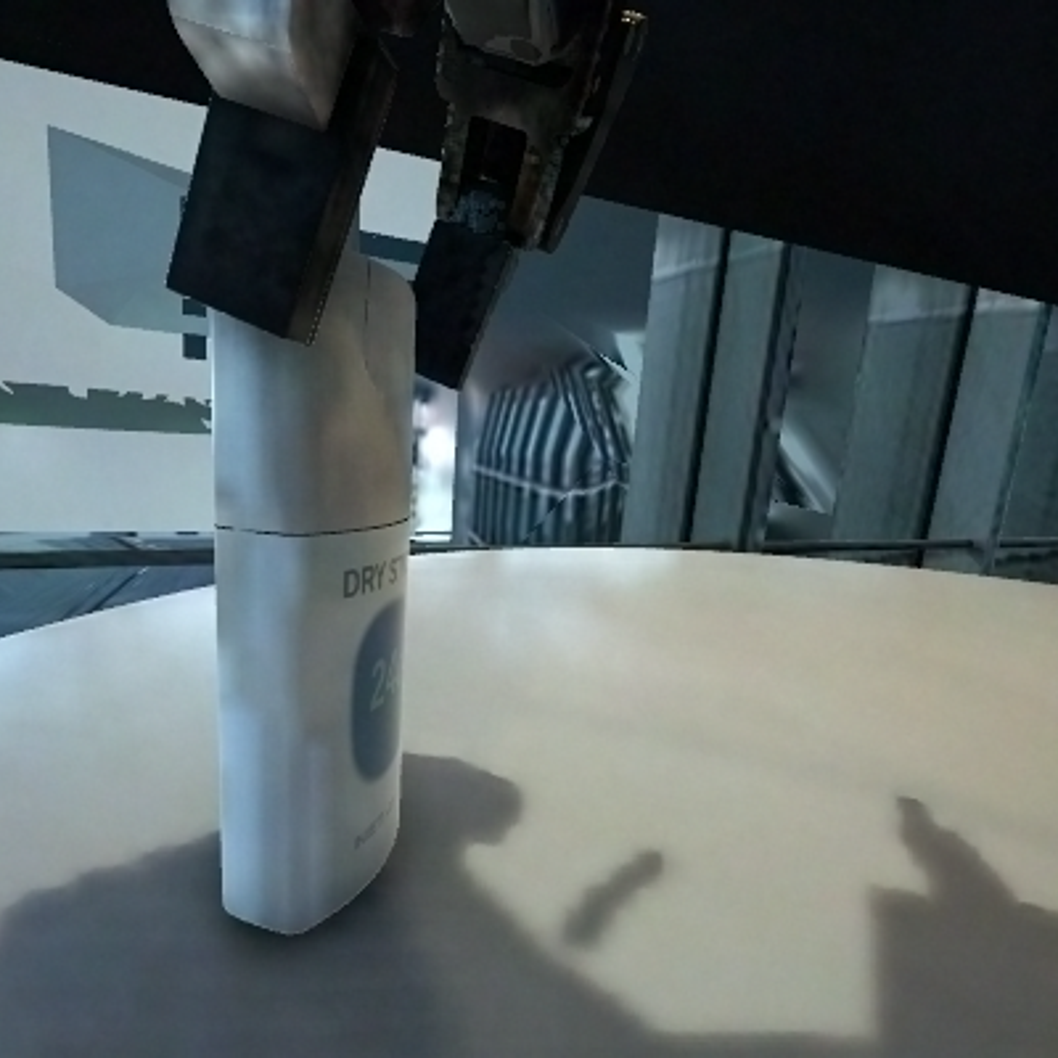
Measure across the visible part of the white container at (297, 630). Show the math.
Real size ≈ 3.6 cm
Edge pixels: (220, 724), (401, 724)
Apparent size = 401 − 220 = 181 px
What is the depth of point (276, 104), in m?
0.07
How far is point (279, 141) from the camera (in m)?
0.07
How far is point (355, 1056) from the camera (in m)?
0.08
